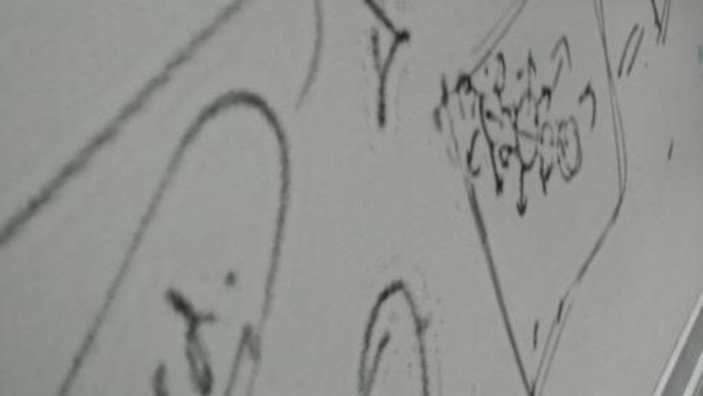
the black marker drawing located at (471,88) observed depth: 27.0 centimetres
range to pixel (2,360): 14.5 centimetres
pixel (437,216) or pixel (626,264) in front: pixel (437,216)
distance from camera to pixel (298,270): 20.5 centimetres
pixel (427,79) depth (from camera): 24.9 centimetres
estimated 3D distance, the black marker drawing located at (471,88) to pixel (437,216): 4.1 centimetres
